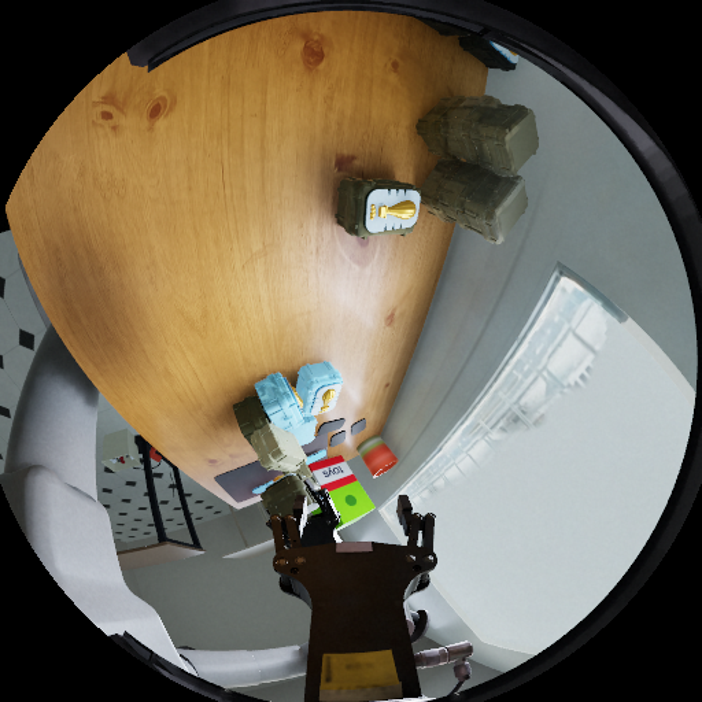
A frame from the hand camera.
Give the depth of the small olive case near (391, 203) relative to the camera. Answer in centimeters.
25.7
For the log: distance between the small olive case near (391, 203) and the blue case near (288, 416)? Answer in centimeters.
34.2
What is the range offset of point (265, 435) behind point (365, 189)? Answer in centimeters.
14.2
